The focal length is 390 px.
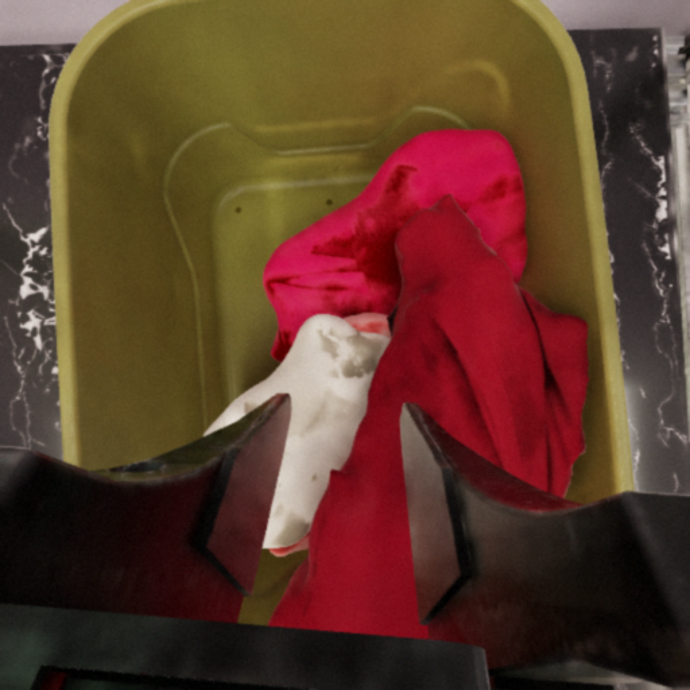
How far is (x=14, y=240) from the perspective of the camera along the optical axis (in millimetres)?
369

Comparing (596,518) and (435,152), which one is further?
(435,152)

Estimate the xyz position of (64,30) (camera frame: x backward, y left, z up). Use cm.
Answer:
(-38.8, 28.3, 31.7)

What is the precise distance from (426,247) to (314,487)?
153 mm

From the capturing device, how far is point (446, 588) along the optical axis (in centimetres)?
8.0

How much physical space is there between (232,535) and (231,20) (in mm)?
260

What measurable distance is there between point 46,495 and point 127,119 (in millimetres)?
277

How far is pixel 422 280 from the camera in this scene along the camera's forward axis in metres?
0.222

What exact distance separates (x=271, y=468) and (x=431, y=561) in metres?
0.055

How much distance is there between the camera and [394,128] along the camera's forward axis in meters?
0.309

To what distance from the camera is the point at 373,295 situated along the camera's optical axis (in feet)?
0.852

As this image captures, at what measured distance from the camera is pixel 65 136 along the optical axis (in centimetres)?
19.9

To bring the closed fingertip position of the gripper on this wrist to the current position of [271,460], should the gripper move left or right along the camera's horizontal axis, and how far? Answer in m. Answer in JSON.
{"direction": "left", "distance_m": 0.024}

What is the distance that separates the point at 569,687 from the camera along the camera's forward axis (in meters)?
0.062

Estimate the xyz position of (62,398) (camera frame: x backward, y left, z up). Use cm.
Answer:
(-19.2, 14.0, -2.6)

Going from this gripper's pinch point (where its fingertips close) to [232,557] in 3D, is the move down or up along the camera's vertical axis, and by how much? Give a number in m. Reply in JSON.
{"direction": "down", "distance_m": 0.031}

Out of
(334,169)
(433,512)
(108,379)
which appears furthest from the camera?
(334,169)

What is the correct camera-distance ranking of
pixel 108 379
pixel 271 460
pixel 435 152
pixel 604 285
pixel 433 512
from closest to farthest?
pixel 433 512 → pixel 271 460 → pixel 604 285 → pixel 108 379 → pixel 435 152

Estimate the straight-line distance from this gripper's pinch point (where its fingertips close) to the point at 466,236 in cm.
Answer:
12.7

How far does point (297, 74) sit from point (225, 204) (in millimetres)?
145

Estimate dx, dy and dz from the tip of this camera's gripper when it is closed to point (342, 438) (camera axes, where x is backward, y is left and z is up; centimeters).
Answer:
(-8.5, 0.2, -3.7)

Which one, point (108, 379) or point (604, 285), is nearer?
point (604, 285)

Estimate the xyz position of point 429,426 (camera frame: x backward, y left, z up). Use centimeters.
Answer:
(-11.4, -2.5, -2.4)

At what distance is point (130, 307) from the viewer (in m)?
0.241

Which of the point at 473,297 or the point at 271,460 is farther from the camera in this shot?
the point at 473,297

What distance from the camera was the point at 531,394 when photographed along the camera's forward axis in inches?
8.03

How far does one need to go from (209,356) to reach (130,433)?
0.372ft
